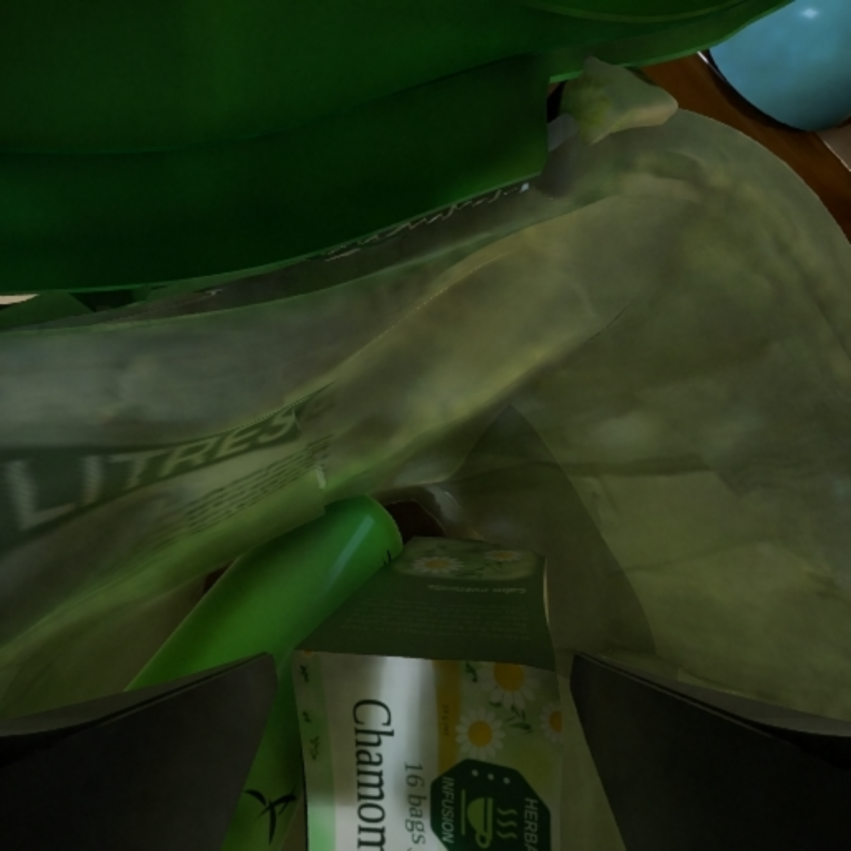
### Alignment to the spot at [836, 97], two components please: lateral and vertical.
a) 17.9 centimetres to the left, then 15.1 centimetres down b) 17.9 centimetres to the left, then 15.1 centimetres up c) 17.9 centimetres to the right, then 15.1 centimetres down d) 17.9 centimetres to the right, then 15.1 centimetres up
d)

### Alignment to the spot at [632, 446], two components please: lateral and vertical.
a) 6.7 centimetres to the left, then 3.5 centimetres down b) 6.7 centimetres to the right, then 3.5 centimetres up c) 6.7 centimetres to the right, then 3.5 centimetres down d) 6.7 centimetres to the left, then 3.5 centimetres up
b)

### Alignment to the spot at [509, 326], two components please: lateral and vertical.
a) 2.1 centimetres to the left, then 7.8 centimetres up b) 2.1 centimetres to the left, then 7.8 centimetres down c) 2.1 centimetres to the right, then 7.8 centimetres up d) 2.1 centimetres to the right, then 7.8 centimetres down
c)

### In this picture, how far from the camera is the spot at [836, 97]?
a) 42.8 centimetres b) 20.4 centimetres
b)

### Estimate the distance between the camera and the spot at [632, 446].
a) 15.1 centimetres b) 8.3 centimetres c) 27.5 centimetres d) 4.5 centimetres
a)

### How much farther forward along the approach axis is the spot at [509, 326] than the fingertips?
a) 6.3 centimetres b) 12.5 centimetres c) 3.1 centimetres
c)

